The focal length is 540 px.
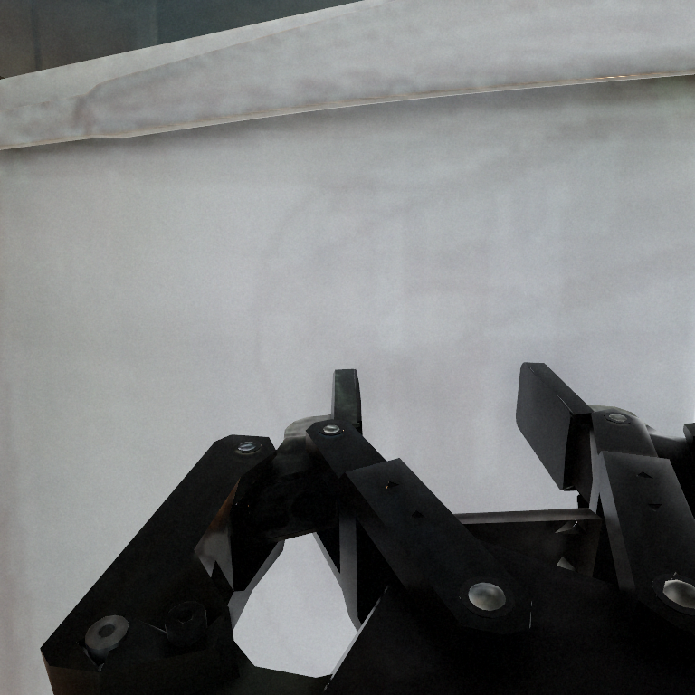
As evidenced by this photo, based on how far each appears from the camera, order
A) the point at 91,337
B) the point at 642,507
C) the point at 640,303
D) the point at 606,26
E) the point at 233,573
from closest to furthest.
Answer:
the point at 642,507 → the point at 233,573 → the point at 606,26 → the point at 640,303 → the point at 91,337

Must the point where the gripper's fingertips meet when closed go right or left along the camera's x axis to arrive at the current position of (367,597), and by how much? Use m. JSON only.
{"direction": "left", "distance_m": 0.024}

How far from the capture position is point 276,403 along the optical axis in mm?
251

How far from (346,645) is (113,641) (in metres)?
0.22

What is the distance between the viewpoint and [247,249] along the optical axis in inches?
9.64

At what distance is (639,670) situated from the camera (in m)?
0.07

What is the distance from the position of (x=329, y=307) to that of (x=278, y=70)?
0.09m

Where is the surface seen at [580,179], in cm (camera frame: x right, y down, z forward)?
(7.9, -5.7, 18.2)

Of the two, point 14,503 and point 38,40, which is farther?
point 38,40

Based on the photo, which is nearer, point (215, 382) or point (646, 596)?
point (646, 596)

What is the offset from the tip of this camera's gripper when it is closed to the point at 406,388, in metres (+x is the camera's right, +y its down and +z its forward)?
(-0.003, 0.004, 0.052)

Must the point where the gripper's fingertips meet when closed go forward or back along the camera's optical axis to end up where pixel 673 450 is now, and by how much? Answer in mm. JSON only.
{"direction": "back", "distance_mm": 52}

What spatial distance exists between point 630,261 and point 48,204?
0.949 ft

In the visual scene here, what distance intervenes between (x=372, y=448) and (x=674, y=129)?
14.4 centimetres

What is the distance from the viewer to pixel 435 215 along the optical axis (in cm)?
20.5

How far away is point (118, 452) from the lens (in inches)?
11.99

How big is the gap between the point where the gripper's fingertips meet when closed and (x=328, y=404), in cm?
8.0

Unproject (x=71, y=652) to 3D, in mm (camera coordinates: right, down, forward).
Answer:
(-34, 38, 67)

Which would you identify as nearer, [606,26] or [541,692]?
[541,692]

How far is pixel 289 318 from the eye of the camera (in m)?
0.24

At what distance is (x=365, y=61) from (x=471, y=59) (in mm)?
34

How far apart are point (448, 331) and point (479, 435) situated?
0.140 feet

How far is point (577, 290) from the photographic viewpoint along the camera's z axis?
0.19 metres

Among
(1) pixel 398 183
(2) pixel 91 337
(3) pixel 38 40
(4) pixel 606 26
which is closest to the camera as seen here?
(4) pixel 606 26

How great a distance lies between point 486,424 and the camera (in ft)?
0.69

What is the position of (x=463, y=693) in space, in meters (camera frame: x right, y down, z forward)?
(0.014, 0.041, 0.064)

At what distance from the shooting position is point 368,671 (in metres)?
0.07
